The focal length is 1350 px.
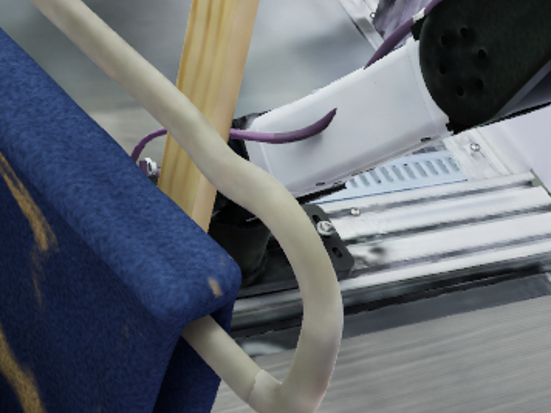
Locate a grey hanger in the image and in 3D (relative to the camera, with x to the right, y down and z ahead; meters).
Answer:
[239,375], at (-0.010, 0.047, 0.377)

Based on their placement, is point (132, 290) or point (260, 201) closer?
point (260, 201)

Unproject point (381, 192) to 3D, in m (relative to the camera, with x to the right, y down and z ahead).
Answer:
(0.086, -0.011, 1.091)

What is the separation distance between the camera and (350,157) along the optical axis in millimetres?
778

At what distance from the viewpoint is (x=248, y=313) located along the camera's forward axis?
963 millimetres

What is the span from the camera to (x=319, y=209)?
1035 millimetres

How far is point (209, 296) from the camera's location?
37.9cm

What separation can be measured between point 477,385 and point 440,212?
175mm

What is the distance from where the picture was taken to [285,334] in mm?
970

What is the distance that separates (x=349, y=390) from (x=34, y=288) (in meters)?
0.531

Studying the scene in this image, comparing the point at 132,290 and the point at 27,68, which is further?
the point at 27,68

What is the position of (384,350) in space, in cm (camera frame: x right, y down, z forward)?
(7.8, 10.2, 96.4)

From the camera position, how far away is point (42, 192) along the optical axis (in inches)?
15.67

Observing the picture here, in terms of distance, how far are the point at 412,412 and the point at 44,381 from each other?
1.721ft

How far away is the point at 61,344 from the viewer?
0.422 meters

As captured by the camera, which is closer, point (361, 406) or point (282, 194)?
point (282, 194)

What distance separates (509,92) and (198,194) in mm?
168

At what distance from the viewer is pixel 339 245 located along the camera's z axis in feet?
3.317
